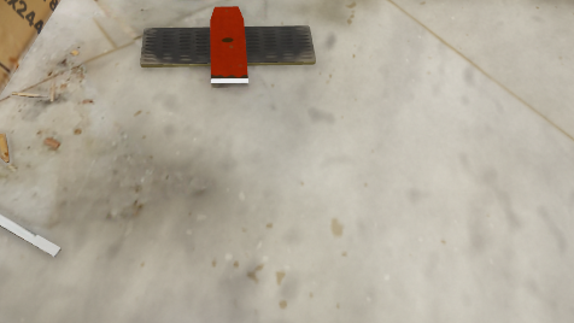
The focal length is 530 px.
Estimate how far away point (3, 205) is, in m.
0.407
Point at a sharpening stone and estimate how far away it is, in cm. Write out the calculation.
Position in the image: (162, 46)
Opposite edges: (141, 48), (210, 46)
Size in pixels = √((210 - 141)² + (48 - 46)²) = 69 px
True size ≈ 6.7 cm
Depth = focal length · true size / size in pixels = 530 · 6.7 / 69 = 51.5 cm
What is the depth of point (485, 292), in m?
0.368
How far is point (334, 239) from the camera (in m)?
0.392
